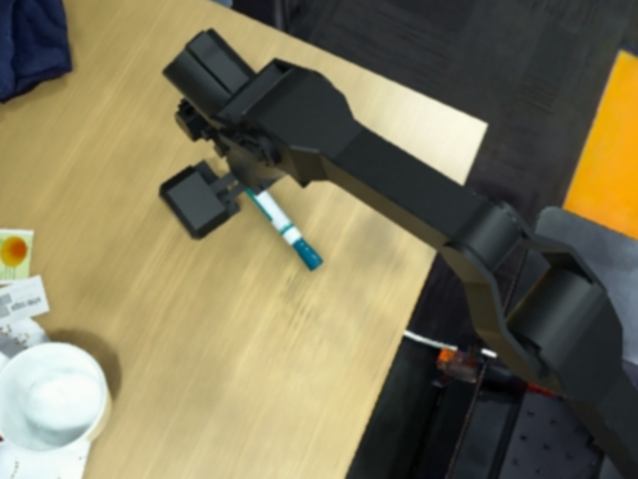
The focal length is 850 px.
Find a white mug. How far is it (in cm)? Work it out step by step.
Location: (23, 409)
Edges: (42, 344), (42, 454)
Span in pixels = 454 − 344 = 110 px
Real span ≈ 9.3 cm
Depth = focal length × real span ÷ span in pixels = 850 × 9.3 ÷ 110 = 71.9 cm
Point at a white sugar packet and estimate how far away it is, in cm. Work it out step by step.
Location: (5, 308)
Edges: (10, 284), (22, 319)
Span in pixels = √((22 − 10)² + (319 − 284)²) = 37 px
Real span ≈ 3.7 cm
Depth = focal length × real span ÷ span in pixels = 850 × 3.7 ÷ 37 = 85.0 cm
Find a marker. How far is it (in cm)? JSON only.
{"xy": [292, 236], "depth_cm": 88.3}
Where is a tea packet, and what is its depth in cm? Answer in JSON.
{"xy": [5, 259], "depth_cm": 84.3}
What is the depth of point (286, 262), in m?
0.891
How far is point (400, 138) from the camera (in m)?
0.956
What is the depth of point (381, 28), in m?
1.836
